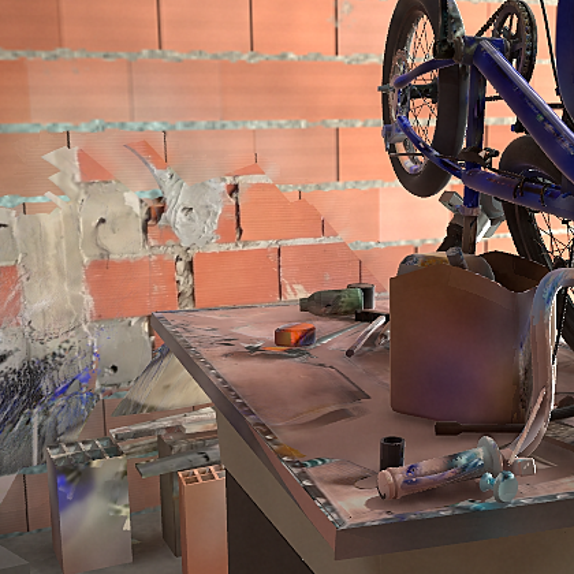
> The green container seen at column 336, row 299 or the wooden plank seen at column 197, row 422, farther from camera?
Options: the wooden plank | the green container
the wooden plank
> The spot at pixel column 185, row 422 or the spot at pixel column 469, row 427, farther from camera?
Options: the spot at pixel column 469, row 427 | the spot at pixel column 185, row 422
the spot at pixel column 185, row 422
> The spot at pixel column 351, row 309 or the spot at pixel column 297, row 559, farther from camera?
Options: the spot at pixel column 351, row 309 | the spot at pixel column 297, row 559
the spot at pixel column 351, row 309
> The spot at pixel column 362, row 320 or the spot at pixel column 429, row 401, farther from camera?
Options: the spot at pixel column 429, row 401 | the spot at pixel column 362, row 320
the spot at pixel column 362, row 320
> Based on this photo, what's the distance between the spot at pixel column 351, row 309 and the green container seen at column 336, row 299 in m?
0.04 metres
